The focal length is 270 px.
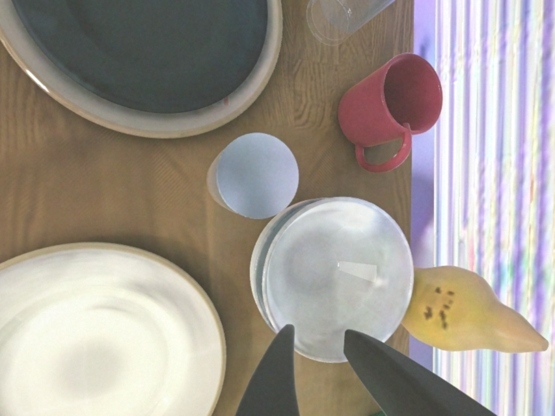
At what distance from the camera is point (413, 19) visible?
0.386 meters

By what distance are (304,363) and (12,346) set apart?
1.015 feet

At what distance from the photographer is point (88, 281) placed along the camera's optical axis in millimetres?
245

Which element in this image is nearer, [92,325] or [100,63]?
[100,63]

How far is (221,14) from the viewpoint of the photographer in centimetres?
27.7

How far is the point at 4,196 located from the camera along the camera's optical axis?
23.0cm

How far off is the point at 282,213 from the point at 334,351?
140mm

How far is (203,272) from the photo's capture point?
0.299 metres

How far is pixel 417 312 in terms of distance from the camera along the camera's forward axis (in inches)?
10.62

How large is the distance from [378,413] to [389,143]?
38.5 cm

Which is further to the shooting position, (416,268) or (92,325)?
(416,268)

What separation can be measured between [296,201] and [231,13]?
0.695 ft

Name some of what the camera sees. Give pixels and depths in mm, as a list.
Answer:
- white bowl [352,276]: 319 mm
- red mug [404,103]: 343 mm
- yellow bottle [467,323]: 234 mm

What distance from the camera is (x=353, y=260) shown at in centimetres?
31.9

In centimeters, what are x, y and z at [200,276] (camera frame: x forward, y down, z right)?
(29.7, 7.6, -8.7)

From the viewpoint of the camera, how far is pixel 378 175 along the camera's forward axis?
37.8 centimetres

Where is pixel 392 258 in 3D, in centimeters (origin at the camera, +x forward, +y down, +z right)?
(28.9, 5.3, 11.8)

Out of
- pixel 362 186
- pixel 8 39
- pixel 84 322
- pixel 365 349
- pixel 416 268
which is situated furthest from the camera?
pixel 362 186
